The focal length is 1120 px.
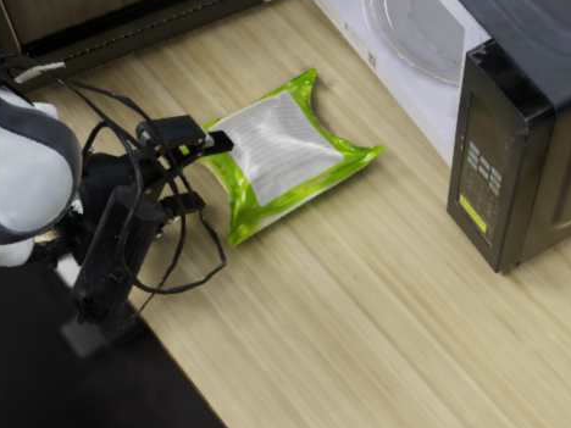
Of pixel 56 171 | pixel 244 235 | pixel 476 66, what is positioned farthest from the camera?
pixel 244 235

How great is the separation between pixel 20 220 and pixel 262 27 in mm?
522

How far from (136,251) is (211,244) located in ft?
0.649

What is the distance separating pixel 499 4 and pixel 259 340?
37.3 centimetres

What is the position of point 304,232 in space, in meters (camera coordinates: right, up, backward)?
(0.018, -0.018, -1.089)

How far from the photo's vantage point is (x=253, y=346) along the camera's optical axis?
40.52 inches

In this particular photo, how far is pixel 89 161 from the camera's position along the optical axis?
959 mm

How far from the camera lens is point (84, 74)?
3.958ft

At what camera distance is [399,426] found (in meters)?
0.981

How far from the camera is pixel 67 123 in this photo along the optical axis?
3.851 feet

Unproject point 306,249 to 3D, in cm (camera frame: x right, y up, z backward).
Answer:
(2.1, -3.4, -107.9)

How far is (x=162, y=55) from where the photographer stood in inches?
47.83

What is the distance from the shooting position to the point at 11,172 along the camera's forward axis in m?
0.758

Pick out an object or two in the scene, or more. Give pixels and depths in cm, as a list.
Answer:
- green noodle packet [284,138]: 108.4 cm

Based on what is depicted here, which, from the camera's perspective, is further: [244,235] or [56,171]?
[244,235]

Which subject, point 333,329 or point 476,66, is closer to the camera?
point 476,66

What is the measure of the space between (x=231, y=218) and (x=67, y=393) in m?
1.026

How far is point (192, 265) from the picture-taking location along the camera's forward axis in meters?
1.077
